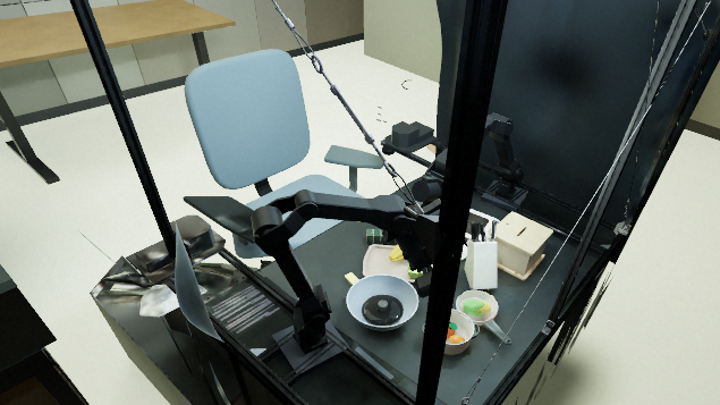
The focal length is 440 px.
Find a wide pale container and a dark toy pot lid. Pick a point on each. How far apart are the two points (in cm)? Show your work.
Wide pale container: pixel (383, 285), depth ≈ 126.2 cm
Dark toy pot lid: pixel (387, 309), depth ≈ 120.3 cm
Offset in the image plane ≈ 6.3 cm
Depth offset = 126.2 − 120.3 = 5.9 cm
Distance = √(offset in the image plane² + depth offset²) = √(6.3² + 5.9²) = 8.6 cm
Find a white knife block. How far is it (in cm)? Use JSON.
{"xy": [479, 277], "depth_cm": 127.7}
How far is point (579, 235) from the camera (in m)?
1.52
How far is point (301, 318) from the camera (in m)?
1.04
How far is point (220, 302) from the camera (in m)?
1.20
